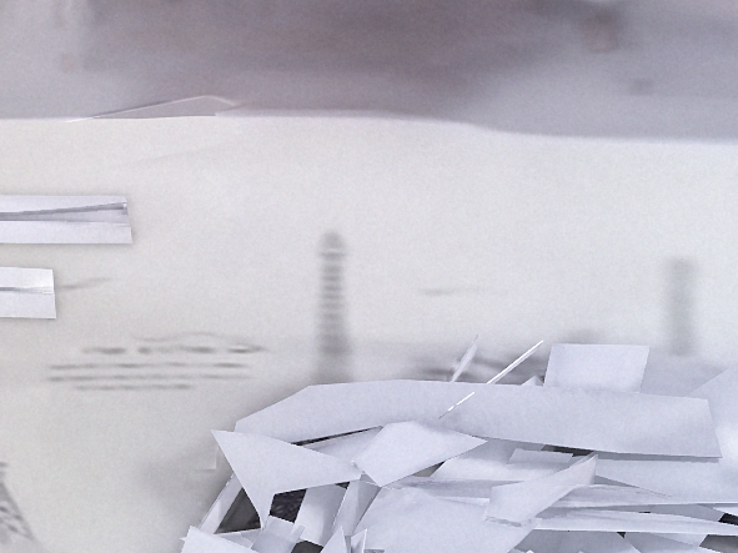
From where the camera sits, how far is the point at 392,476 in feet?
6.69

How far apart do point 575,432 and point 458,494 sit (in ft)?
0.35

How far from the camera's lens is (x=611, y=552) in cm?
205.2

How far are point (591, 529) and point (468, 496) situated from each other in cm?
10.0

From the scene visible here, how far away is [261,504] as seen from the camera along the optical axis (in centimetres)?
205.7

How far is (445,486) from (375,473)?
59 mm

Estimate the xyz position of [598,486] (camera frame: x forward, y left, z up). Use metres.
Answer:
(2.105, -0.176, -0.161)

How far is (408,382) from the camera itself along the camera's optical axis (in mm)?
2107

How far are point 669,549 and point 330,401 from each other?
0.28 metres

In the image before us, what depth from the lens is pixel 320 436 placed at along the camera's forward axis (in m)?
2.09

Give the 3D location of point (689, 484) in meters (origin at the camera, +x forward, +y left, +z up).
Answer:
(2.084, -0.244, -0.158)

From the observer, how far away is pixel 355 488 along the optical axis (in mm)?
2057

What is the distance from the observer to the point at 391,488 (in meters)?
2.05

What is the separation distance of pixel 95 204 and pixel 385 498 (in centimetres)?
38.1

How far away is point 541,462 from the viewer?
2117 mm

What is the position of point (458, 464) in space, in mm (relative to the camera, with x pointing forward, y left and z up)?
(2108, -69, -145)

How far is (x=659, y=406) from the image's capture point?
2.10 meters

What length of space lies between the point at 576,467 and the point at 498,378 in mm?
131
